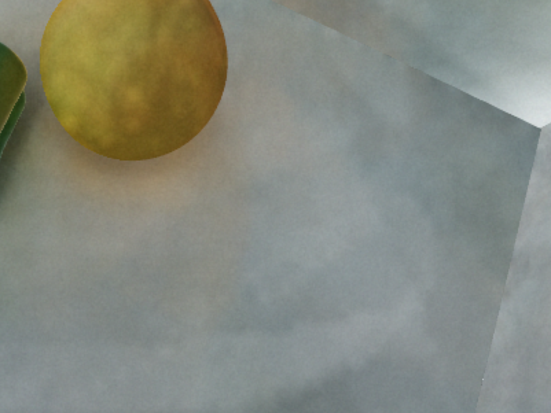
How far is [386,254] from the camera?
0.244 metres

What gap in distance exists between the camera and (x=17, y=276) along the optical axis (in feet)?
0.655

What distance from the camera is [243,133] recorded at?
0.241 m

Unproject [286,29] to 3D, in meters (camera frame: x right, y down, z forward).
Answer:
(0.004, -0.078, 0.260)

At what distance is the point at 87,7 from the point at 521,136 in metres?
0.198

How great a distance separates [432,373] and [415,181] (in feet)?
0.249

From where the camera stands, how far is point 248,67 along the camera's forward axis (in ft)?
0.819

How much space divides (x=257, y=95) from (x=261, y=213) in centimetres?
5.1

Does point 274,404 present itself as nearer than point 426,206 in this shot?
Yes

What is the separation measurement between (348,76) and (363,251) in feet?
0.253

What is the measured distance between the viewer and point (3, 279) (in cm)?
19.8

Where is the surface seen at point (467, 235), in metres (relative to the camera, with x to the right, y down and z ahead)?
(0.077, 0.011, 0.257)

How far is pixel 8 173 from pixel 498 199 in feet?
0.653

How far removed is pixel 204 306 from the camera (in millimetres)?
217

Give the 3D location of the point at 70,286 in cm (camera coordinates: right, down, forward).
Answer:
(-7.3, 2.8, 20.4)

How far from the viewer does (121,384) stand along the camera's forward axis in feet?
0.659

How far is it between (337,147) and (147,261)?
0.302 feet

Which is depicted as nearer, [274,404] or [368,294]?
[274,404]

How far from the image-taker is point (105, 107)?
0.174 meters

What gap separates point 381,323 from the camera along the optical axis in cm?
23.5
